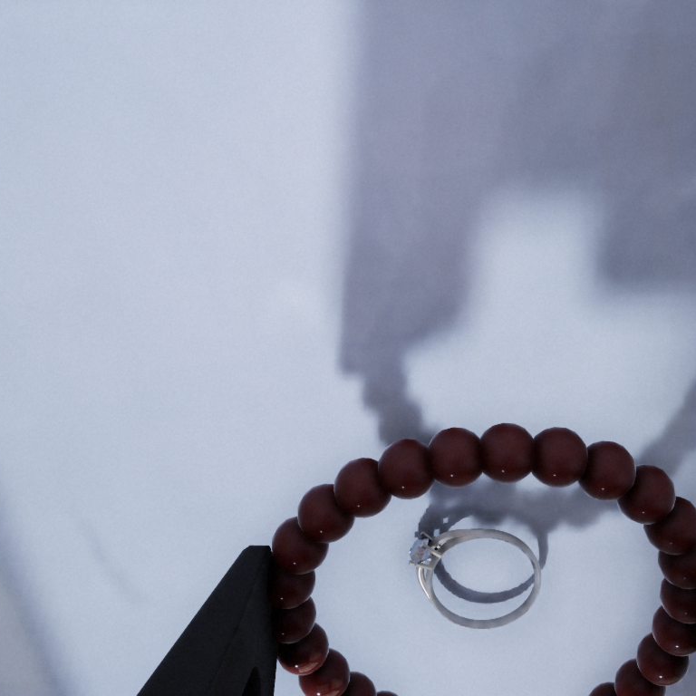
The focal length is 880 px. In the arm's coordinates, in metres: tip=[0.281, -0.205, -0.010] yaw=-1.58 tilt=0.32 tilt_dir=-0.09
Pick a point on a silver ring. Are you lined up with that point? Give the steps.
Silver ring: at (458, 536)
Where the gripper would land: (479, 471)
Error right in the image ≈ -0.003 m
Error up in the image ≈ -0.010 m
Image right, in the arm's axes = (cos(yaw), sin(yaw)) = (cos(-1.58), sin(-1.58)) = (-0.009, -1.000)
Image up, in the arm's axes = (-sin(yaw), cos(yaw)) = (1.000, -0.009)
Move = error right · image right + error up · image up = -0.003 · (-0.009, -1.000) + (-0.010) · (1.000, -0.009) = (-0.010, 0.003) m
Goal = tip + move = (0.281, -0.205) + (-0.010, 0.003) = (0.271, -0.202) m
Distance to move = √((-0.010)² + 0.003²) = 0.010 m
Lined up (within 0.02 m)? 0.010 < 0.02, so yes
